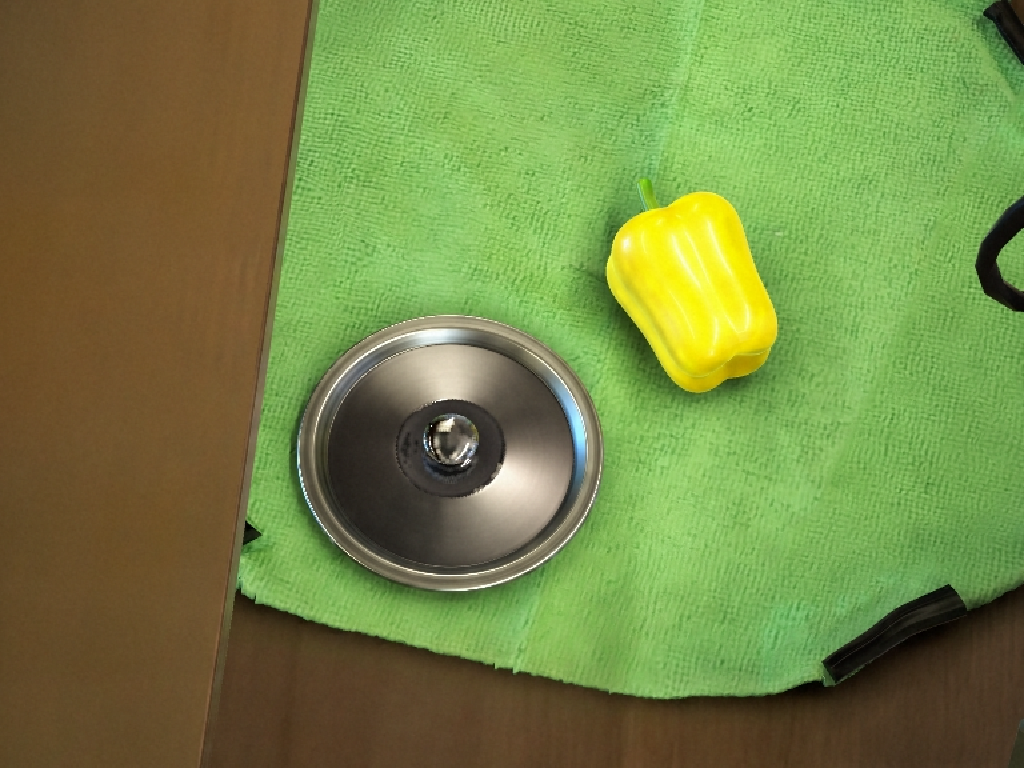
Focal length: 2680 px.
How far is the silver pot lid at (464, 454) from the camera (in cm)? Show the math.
Actual span ≈ 9.8 cm
Endpoints: (297, 454), (604, 454)
Span in the image = 604 - 297 = 307 px
Depth = focal length * actual span / span in the image = 2680 * 9.8 / 307 = 85.6 cm
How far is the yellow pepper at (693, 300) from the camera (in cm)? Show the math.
Actual span ≈ 7.2 cm
Endpoints: (644, 178), (725, 379)
Span in the image = sqrt((725 - 644)^2 + (379 - 178)^2) = 217 px
Depth = focal length * actual span / span in the image = 2680 * 7.2 / 217 = 88.9 cm
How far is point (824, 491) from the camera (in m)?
0.861
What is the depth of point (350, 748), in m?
0.826
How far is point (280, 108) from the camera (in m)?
0.776
